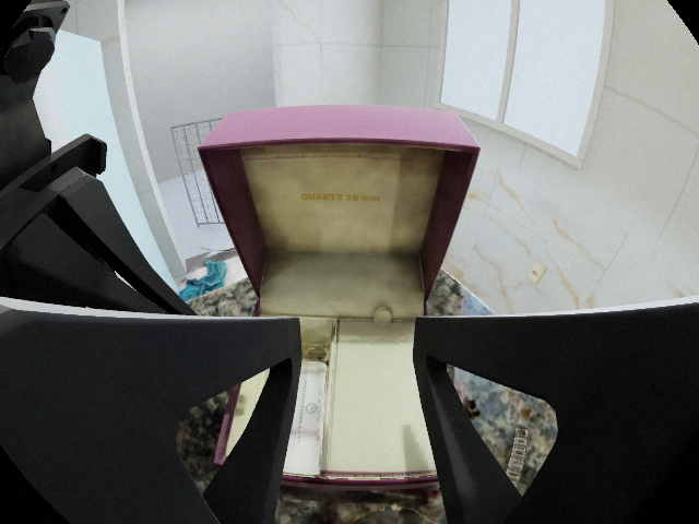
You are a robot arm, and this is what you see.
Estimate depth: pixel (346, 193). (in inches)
6.0 inches

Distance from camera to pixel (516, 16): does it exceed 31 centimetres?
yes

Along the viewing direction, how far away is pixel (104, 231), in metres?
0.073 metres

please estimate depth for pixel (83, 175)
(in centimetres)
7.1 centimetres

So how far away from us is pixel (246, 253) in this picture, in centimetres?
15.0 centimetres

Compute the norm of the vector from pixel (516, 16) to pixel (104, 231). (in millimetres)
1446 millimetres

